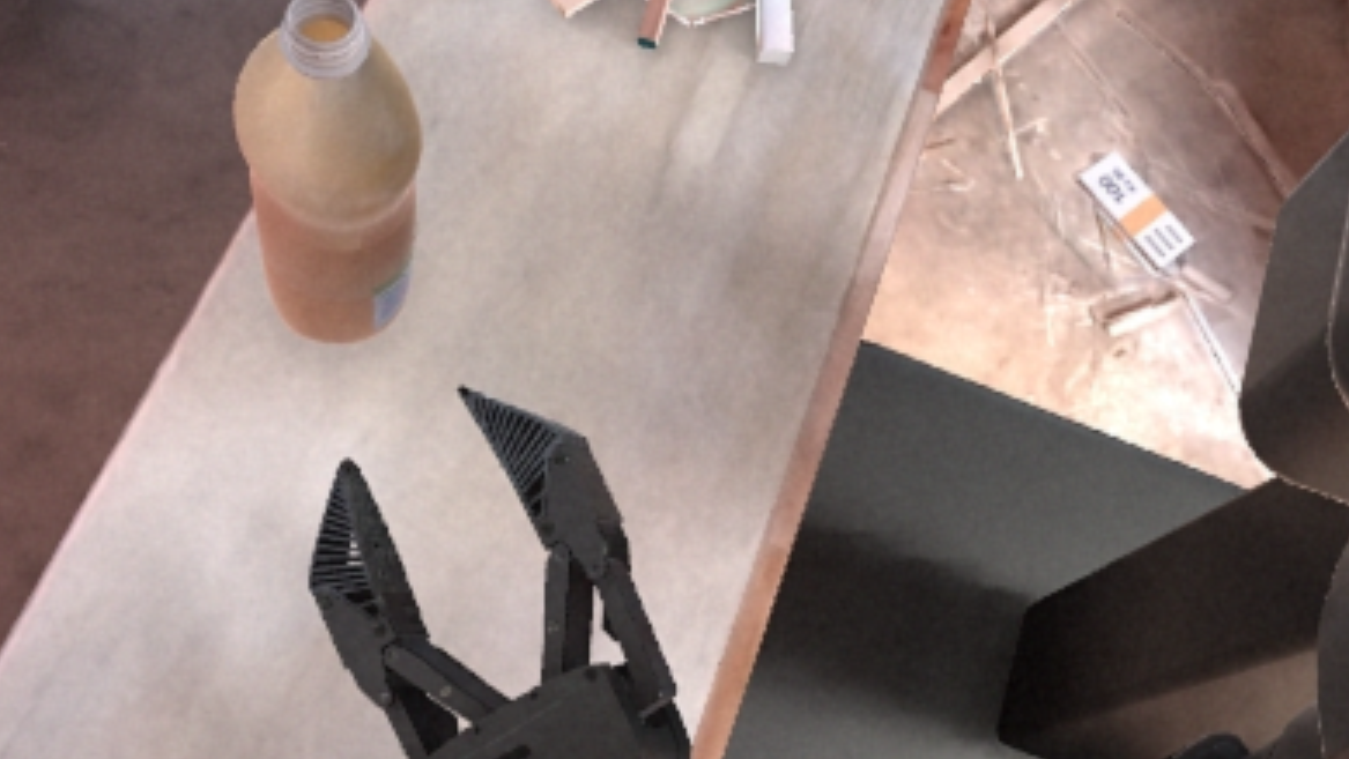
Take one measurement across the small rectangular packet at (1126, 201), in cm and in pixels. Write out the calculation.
True span ≈ 17.2 cm
Opposite edges: (1095, 166), (1175, 256)
Span in pixels = √((1175 − 1095)² + (256 − 166)²) = 120 px
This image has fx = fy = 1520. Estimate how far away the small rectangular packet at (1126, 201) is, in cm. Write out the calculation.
Distance = focal length × true span / span in pixels = 1520 × 17.2 / 120 = 217.9 cm
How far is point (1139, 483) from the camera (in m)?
1.652
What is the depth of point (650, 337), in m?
0.952
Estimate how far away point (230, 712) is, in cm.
81.5
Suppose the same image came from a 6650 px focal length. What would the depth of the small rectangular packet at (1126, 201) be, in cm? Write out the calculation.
Distance = focal length × true span / span in pixels = 6650 × 17.2 / 120 = 953.2 cm
